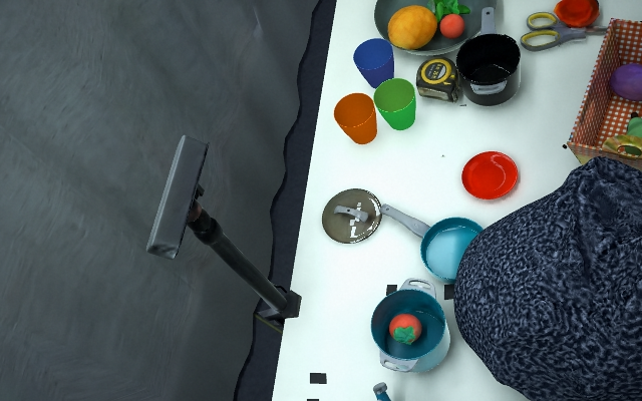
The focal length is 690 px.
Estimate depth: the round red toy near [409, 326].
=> The depth is 1.07 m.
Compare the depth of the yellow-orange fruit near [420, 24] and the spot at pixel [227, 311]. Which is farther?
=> The spot at pixel [227, 311] is deeper.
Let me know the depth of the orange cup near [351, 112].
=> Approximately 1.33 m.
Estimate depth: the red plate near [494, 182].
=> 1.20 m.
